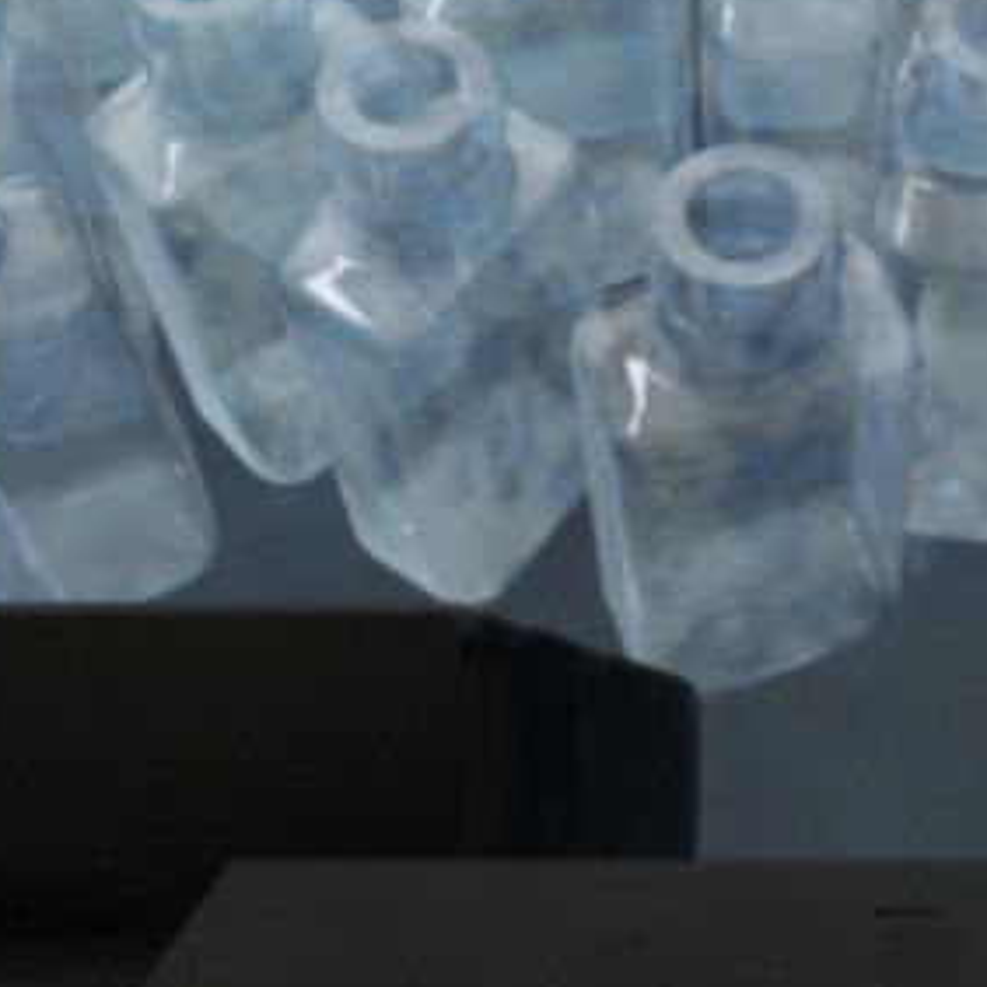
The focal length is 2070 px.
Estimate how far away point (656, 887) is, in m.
0.06
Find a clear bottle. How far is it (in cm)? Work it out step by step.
Position in the image: (733, 579)
Edge pixels: (581, 442), (919, 393)
Size in pixels = sqrt((919 - 581)**2 + (442 - 393)**2) = 342 px
True size ~ 3.6 cm
Depth = focal length * true size / size in pixels = 2070 * 3.6 / 342 = 21.8 cm
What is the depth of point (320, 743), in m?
0.09
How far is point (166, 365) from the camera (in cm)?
28.4
